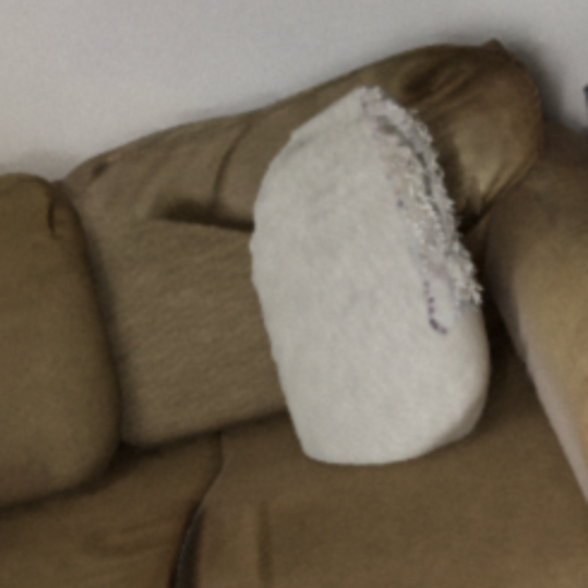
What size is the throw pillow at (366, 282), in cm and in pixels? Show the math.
Physical span ≈ 45.5 cm
Opposite edges: (321, 113), (413, 458)
Apparent span = √((413 − 321)² + (458 − 113)²) = 357 px
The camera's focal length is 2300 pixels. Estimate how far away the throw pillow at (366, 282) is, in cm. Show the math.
Distance = focal length × physical span ÷ apparent span = 2300 × 45.5 ÷ 357 = 293.1 cm
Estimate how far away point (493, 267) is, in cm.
302.9
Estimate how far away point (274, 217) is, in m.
2.951
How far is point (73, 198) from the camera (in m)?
3.119
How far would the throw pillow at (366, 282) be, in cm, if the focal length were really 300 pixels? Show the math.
Distance = focal length × physical span ÷ apparent span = 300 × 45.5 ÷ 357 = 38.2 cm
